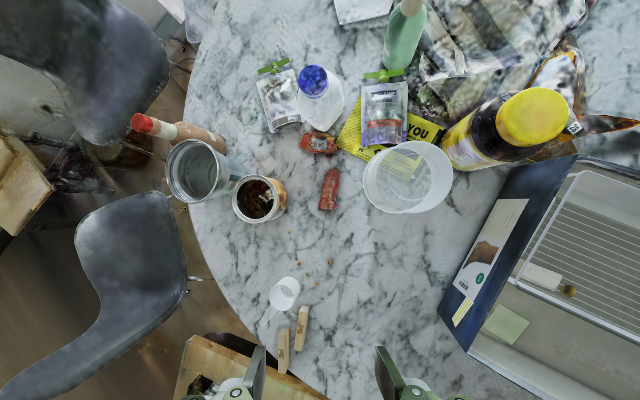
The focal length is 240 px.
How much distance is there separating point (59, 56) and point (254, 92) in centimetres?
104.5

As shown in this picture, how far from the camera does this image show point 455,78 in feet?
1.117

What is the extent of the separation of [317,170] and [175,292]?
72.6 centimetres

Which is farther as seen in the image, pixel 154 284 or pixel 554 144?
pixel 154 284

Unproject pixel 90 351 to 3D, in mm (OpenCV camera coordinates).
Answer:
(-682, 446, 659)

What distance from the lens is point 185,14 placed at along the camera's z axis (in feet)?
3.245

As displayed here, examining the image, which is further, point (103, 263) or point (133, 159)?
point (133, 159)

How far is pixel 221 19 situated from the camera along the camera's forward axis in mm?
474

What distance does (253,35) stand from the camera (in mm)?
464

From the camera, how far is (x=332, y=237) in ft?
1.461

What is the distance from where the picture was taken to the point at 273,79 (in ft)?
1.463

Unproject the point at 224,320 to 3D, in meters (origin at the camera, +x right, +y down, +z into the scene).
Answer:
(-0.541, 0.675, 1.296)

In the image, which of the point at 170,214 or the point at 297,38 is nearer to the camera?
the point at 297,38

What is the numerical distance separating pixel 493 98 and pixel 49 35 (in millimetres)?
1430

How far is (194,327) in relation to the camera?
4.353ft

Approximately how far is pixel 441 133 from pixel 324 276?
321mm

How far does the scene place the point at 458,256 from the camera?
41.3 cm
